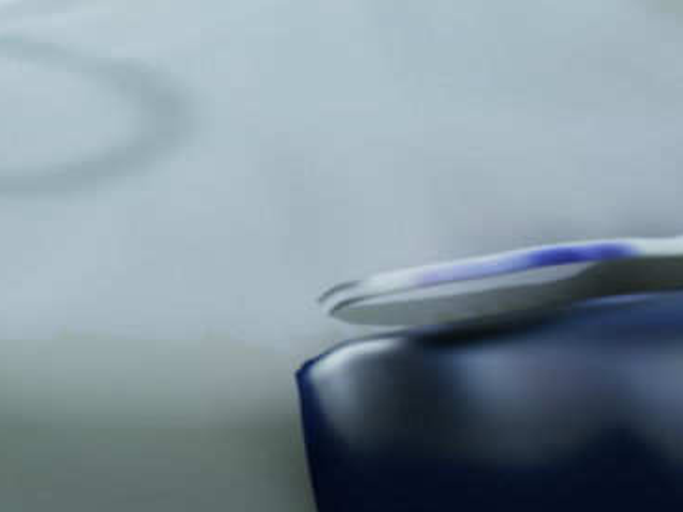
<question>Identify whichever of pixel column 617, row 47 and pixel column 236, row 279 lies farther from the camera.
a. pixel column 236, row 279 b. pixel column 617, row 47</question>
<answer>b.</answer>
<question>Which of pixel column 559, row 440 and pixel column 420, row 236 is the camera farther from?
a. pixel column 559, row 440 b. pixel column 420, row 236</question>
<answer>b.</answer>
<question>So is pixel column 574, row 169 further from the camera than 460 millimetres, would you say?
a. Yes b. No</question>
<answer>b.</answer>
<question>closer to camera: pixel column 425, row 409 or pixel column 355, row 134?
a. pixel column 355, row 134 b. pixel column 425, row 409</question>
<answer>b.</answer>
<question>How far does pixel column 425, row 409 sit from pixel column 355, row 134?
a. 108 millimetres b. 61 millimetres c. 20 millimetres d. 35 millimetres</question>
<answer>a.</answer>
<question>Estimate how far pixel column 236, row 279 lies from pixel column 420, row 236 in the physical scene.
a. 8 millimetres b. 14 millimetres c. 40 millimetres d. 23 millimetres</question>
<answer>c.</answer>
